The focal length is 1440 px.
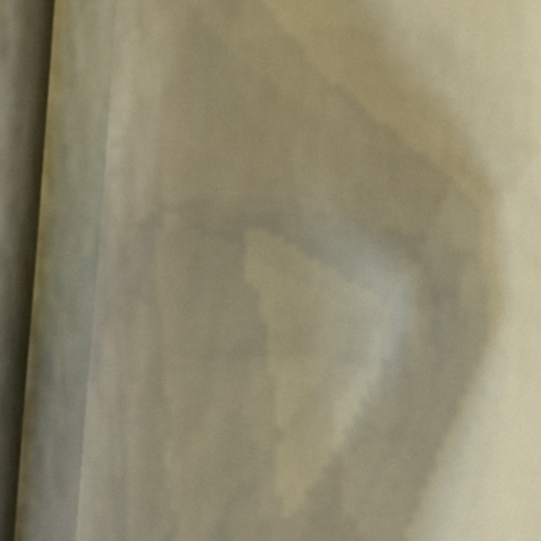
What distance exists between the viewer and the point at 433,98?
4.27 inches

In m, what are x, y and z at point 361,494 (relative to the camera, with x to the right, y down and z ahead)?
(0.007, 0.016, 0.106)

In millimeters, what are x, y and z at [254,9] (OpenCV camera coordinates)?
(-1, -17, 94)

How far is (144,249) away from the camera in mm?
89

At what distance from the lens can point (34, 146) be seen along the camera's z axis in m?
0.094

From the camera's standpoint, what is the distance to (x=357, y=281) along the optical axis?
103 millimetres

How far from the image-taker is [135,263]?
0.088m

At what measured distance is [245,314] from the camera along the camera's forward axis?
95 mm

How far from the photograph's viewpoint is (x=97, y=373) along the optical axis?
88 millimetres

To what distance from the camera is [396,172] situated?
10.6 cm

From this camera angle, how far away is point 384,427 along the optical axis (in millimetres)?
107
